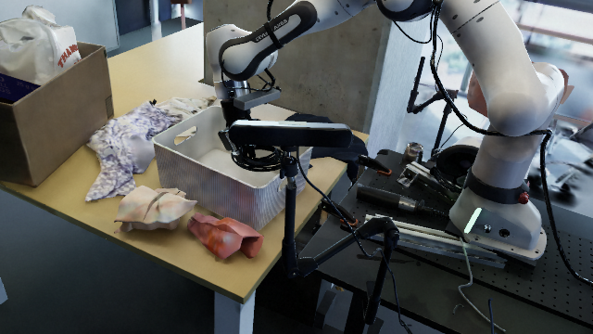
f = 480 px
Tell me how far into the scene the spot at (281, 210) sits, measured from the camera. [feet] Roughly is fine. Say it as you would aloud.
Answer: Four feet
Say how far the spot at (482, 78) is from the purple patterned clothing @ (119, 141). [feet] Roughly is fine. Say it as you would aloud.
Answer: Four feet
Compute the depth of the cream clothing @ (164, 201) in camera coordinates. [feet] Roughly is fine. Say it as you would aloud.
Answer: Four feet
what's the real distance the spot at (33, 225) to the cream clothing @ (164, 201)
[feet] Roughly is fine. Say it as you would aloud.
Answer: Five feet
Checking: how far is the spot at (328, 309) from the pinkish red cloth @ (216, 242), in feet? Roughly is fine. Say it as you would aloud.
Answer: Three feet
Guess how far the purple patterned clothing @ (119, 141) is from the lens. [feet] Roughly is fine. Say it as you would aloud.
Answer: Five feet
